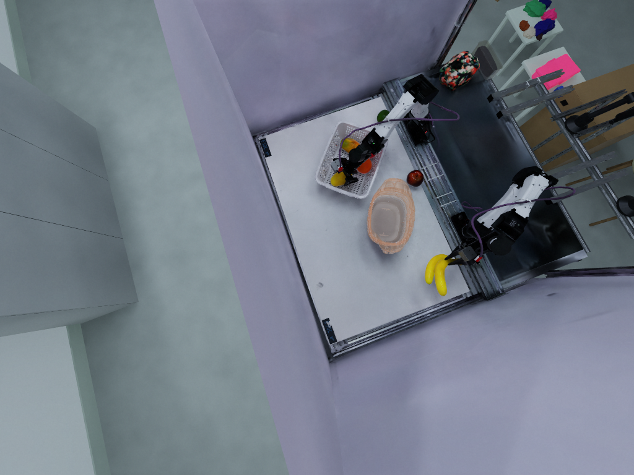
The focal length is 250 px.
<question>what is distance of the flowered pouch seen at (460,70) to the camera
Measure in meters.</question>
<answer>As far as I can tell, the flowered pouch seen at (460,70) is 1.31 m from the camera.</answer>
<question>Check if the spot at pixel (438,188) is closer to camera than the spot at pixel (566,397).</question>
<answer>No</answer>
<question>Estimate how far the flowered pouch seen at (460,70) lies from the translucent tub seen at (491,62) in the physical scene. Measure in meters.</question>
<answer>The direct distance between the translucent tub seen at (491,62) and the flowered pouch seen at (460,70) works out to 0.18 m.</answer>
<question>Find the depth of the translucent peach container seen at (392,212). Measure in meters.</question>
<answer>The z-distance from the camera to the translucent peach container seen at (392,212) is 1.27 m.</answer>
